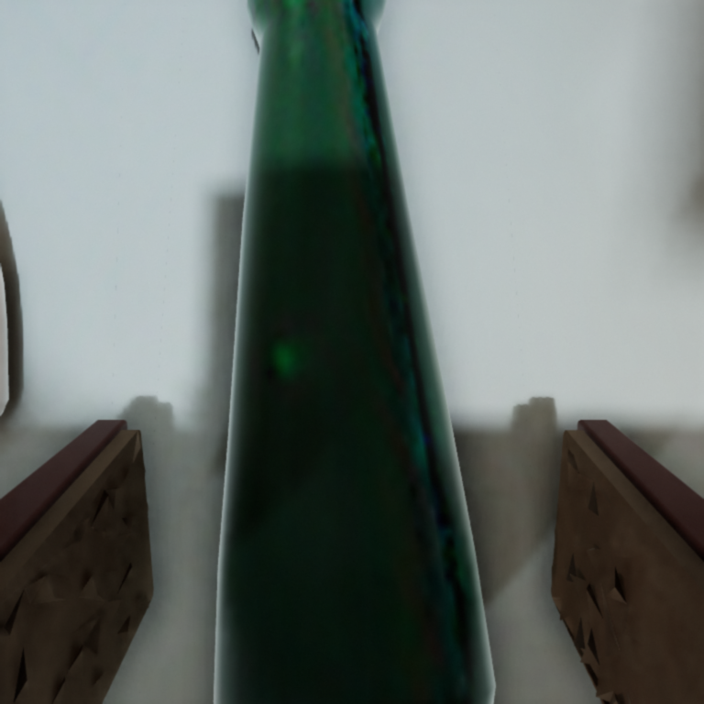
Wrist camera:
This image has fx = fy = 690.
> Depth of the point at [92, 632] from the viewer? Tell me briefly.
6.5 cm or so.
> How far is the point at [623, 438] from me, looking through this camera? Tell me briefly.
The point at [623, 438] sits about 7.6 cm away.
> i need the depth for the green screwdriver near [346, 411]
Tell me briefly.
Approximately 7.3 cm.
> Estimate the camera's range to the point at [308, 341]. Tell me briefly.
About 7.6 cm from the camera.
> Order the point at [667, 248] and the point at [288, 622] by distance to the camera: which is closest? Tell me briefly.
I'd say the point at [288, 622].
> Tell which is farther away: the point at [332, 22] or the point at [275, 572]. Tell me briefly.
The point at [332, 22].
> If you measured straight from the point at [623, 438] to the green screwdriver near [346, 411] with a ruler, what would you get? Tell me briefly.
Looks like 3.1 cm.
